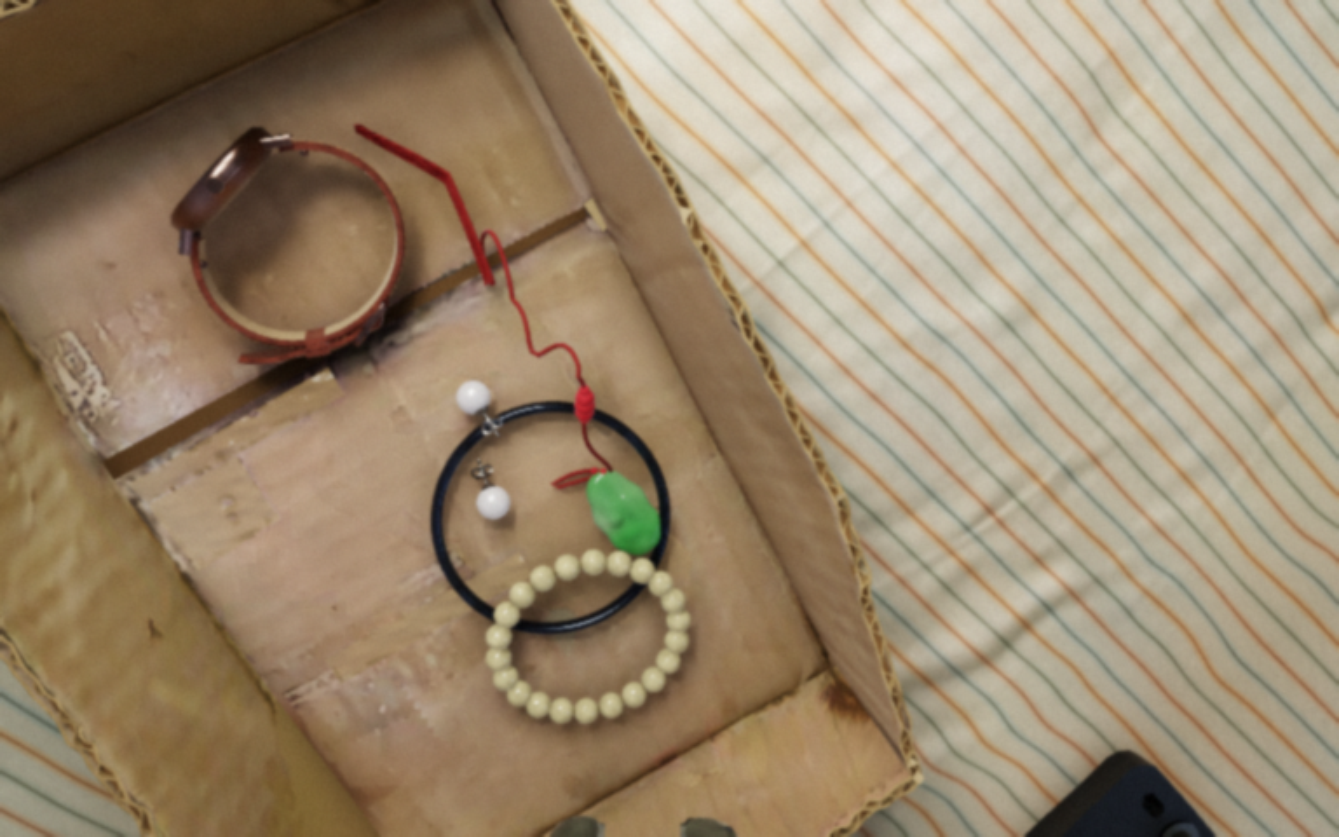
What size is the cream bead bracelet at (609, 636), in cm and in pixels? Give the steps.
Real span ≈ 5.9 cm
Edge pixels: (486, 636), (688, 636)
Span in pixels = 688 - 486 = 202 px
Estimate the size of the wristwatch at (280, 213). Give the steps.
Real span ≈ 5.6 cm
Edge pixels: (238, 138), (351, 341)
Span in pixels = √((351 - 238)² + (341 - 138)²) = 232 px
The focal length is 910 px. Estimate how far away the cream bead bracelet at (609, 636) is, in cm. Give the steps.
Distance = focal length · real span / span in pixels = 910 · 5.9 / 202 = 26.6 cm
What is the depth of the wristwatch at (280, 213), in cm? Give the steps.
Distance = focal length · real span / span in pixels = 910 · 5.6 / 232 = 22.0 cm
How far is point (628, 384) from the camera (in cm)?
26.8
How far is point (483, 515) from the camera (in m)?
0.258
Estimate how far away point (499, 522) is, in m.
0.267
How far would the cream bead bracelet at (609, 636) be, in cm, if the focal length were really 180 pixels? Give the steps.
Distance = focal length · real span / span in pixels = 180 · 5.9 / 202 = 5.3 cm
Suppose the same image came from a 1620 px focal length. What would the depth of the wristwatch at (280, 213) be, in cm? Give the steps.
Distance = focal length · real span / span in pixels = 1620 · 5.6 / 232 = 39.1 cm
